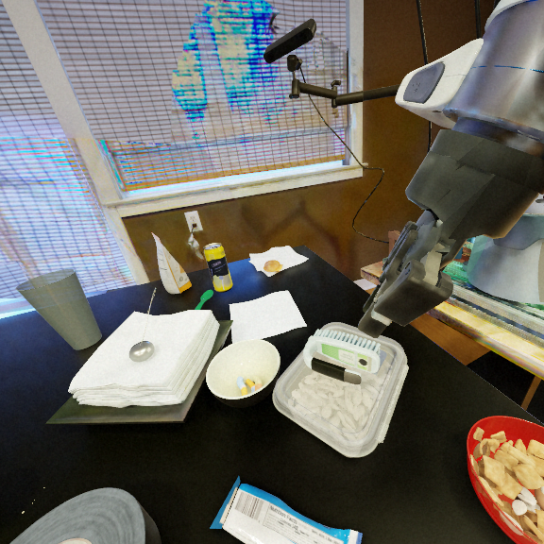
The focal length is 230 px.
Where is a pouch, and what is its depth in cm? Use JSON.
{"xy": [173, 280], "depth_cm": 70.4}
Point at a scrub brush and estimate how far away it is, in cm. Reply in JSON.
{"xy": [333, 342], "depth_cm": 33.5}
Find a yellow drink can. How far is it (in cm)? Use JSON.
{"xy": [210, 252], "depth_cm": 65.3}
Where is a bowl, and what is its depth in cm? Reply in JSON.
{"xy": [265, 360], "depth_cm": 41.2}
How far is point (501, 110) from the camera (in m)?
0.121
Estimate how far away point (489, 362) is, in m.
0.605
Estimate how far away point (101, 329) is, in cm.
61.7
